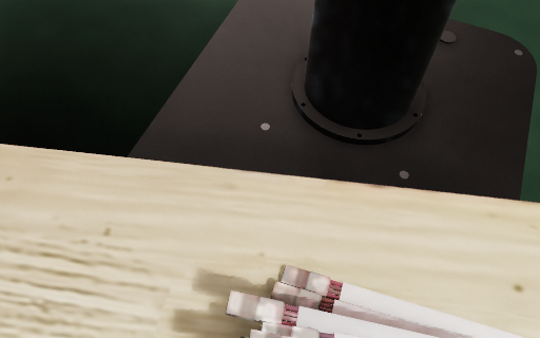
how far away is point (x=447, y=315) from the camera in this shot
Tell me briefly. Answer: 15 cm or so.
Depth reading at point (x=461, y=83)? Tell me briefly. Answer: About 71 cm from the camera.
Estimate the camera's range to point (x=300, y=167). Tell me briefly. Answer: 62 cm from the camera.
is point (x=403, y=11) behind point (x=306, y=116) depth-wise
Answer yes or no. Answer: No.
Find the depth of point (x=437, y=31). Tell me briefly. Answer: 53 cm from the camera.
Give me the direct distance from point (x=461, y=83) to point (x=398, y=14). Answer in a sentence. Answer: They're about 28 cm apart.
